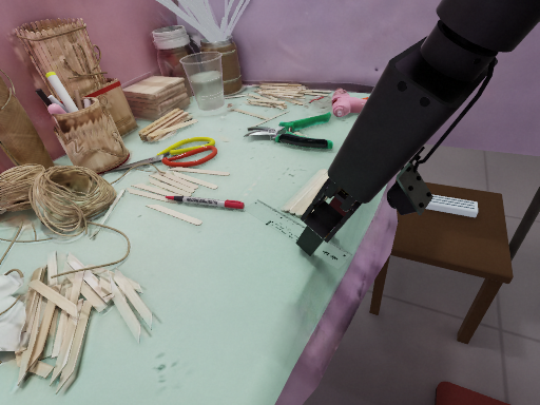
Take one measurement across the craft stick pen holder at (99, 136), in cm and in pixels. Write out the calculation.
Real span ~ 10.9 cm
Edges: (76, 110), (106, 171)
Span in pixels = sqrt((106 - 76)**2 + (171 - 110)**2) = 68 px
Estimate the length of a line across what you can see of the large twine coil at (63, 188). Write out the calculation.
Real span ~ 9.6 cm
Edges: (48, 227), (73, 165)
Span in pixels = sqrt((73 - 48)**2 + (227 - 165)**2) = 67 px
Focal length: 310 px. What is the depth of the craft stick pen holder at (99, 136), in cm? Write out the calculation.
Depth = focal length * real span / span in pixels = 310 * 10.9 / 68 = 49.7 cm
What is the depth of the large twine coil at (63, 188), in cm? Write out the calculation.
Depth = focal length * real span / span in pixels = 310 * 9.6 / 67 = 44.4 cm
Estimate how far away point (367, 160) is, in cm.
20.7
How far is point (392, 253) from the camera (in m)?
0.868
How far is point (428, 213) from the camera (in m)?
0.950
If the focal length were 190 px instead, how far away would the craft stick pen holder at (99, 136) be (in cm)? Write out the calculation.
Depth = focal length * real span / span in pixels = 190 * 10.9 / 68 = 30.5 cm
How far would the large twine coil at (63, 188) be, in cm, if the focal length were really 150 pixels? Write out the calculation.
Depth = focal length * real span / span in pixels = 150 * 9.6 / 67 = 21.5 cm
